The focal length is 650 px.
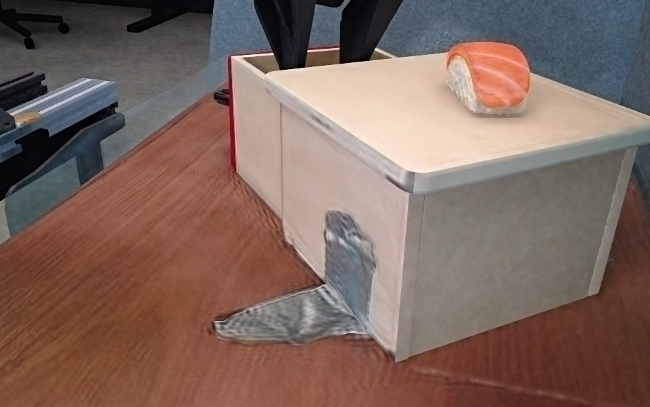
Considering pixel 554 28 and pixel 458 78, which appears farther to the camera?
pixel 554 28

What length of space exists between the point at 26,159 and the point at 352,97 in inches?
13.35

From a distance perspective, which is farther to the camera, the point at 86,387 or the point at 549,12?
the point at 549,12

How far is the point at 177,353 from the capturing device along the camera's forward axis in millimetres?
304

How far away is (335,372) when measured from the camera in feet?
0.964

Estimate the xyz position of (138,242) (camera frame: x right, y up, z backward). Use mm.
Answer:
(-112, -23, -394)

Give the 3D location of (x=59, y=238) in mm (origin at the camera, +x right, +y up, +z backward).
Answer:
(-159, -21, -396)

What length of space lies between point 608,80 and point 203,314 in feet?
1.841

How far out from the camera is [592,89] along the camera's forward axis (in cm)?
71.1

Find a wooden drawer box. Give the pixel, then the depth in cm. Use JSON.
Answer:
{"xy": [476, 248], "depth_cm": 29.3}

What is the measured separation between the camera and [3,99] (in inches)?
24.97

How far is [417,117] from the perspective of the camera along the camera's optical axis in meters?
0.301

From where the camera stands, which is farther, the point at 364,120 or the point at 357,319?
the point at 357,319

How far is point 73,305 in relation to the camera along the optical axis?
33.6cm

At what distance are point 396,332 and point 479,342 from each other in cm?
5.0

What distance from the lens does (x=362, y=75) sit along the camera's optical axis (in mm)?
360

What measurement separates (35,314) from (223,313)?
93 mm

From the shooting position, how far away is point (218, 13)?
79.1 centimetres
